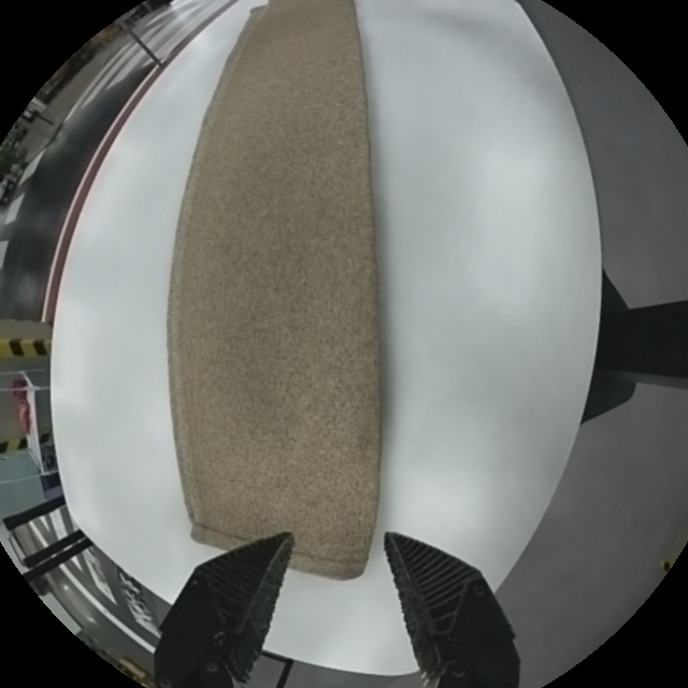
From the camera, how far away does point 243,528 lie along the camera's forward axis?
168 mm

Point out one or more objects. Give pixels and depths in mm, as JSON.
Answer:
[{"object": "long brown towel", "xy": [297, 238], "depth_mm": 169}]

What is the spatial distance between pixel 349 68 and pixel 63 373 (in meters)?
0.477

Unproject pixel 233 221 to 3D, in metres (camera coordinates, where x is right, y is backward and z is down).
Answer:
(-0.081, -0.176, -0.090)

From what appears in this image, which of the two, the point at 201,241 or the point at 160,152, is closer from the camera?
the point at 201,241

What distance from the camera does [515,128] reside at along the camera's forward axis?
0.154m

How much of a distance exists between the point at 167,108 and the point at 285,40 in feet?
0.571

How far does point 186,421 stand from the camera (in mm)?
178

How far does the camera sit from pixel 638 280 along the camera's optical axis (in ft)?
2.501

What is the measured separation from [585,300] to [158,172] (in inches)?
16.08

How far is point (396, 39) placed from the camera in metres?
0.168

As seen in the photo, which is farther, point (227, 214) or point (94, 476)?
point (94, 476)

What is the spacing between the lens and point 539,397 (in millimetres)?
154

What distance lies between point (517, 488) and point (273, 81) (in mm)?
419

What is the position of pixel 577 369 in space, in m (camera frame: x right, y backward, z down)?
(0.172, -0.149, 0.019)

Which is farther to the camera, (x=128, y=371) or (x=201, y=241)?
(x=128, y=371)

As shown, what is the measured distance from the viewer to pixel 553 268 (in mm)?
153

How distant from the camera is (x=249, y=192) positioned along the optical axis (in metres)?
0.175
